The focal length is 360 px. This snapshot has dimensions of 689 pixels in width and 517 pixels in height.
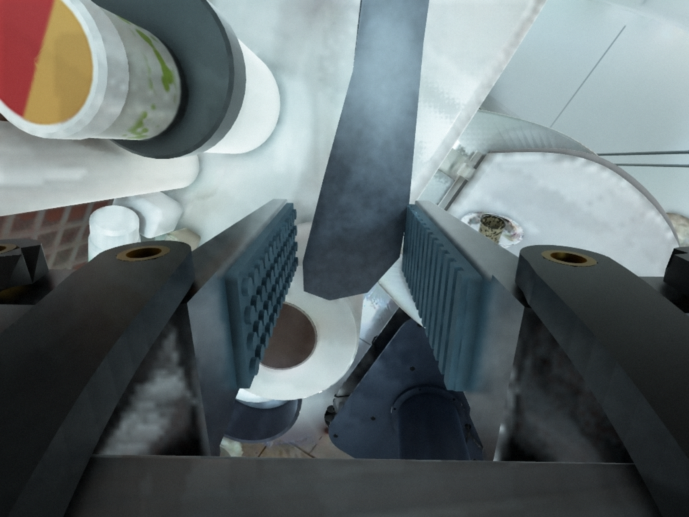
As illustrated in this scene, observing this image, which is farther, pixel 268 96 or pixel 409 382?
pixel 409 382

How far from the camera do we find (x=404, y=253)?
11.3 cm

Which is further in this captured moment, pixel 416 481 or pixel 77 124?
pixel 77 124

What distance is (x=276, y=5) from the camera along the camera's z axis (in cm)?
26.8

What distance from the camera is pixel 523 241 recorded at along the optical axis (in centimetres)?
58.9

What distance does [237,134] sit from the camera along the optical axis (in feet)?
0.764

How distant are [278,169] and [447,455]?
26.83 inches

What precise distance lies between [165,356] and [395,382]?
94.8 centimetres

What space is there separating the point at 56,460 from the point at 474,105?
0.306 metres

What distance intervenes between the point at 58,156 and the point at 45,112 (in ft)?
0.148

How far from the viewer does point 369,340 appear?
120.2 centimetres

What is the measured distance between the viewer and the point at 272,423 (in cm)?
112.6

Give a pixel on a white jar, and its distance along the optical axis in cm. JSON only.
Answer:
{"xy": [254, 124], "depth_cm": 24.5}

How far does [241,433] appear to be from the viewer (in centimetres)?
110.6

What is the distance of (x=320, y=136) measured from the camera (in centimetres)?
29.0

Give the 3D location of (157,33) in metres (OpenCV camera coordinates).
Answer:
(-0.095, -0.113, 0.179)

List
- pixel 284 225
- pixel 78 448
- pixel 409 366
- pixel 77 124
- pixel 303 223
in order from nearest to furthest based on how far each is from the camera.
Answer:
pixel 78 448 → pixel 284 225 → pixel 77 124 → pixel 303 223 → pixel 409 366

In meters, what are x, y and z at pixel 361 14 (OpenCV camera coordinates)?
(0.004, -0.062, 0.090)
